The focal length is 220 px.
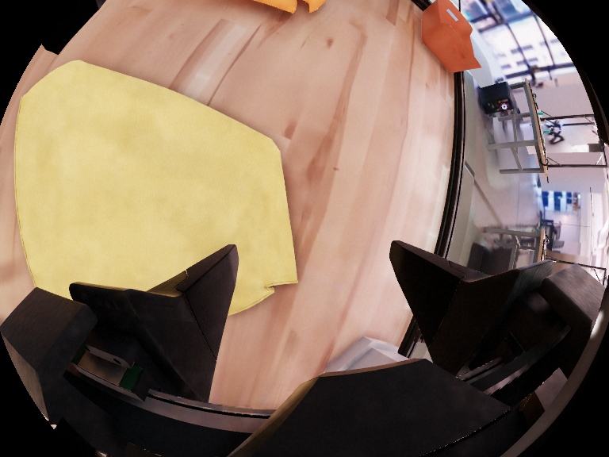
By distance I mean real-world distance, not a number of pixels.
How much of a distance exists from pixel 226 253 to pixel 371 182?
0.20 metres

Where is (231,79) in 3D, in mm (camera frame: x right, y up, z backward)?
(-69, 141, -169)

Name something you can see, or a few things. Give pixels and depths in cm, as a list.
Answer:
- orange-red basket (435, 30): 23.6 cm

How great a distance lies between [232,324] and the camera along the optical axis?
0.628ft

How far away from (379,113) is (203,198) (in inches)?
8.95

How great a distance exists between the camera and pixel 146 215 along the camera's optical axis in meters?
0.15

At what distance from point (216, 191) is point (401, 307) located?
0.934 feet

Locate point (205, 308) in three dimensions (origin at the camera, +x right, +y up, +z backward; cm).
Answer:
(-3.6, -2.9, -7.1)

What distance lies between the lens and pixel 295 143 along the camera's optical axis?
0.20m

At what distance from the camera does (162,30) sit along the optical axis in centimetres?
12.8

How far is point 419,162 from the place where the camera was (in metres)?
0.28

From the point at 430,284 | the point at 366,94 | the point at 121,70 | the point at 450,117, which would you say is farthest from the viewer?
the point at 450,117

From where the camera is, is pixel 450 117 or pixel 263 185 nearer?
pixel 263 185

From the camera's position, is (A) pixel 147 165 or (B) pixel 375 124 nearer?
(A) pixel 147 165

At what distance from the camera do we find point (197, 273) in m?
0.07

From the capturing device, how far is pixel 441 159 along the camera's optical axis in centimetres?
30.4

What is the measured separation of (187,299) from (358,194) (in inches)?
8.26

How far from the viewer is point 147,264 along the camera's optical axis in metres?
0.15
